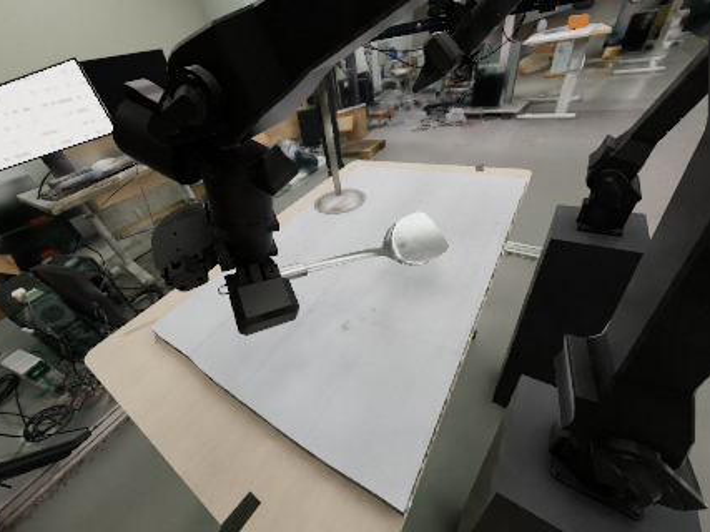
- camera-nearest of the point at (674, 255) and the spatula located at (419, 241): the point at (674, 255)
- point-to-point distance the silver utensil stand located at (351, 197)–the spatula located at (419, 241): 35.1 centimetres
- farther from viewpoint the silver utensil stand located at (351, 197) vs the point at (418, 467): the silver utensil stand located at (351, 197)
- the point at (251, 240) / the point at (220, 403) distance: 28.2 centimetres
